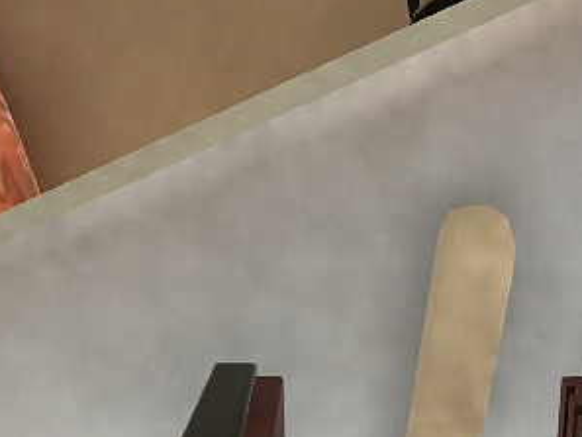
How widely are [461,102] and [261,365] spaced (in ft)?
0.144

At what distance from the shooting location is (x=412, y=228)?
11.5 cm

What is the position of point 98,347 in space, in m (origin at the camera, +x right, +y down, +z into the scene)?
(-0.025, 0.017, 0.126)

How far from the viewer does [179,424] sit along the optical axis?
13.1 cm

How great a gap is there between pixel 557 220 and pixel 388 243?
0.021 meters

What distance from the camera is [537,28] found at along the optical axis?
10.4 cm

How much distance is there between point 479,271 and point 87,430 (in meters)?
0.061

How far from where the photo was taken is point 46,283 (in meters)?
0.122

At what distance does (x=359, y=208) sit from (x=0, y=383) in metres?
0.054

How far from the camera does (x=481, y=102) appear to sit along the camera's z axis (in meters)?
0.107

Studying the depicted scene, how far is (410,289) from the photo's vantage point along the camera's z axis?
11.9cm

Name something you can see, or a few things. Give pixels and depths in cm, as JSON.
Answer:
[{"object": "pale beige utensil", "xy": [483, 291], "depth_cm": 10.4}]

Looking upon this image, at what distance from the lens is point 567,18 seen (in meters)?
0.103

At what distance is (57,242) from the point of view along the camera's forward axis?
0.120 metres

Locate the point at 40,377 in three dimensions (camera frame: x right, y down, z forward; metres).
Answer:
(-0.033, 0.021, 0.128)

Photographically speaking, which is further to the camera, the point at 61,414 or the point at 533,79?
the point at 61,414
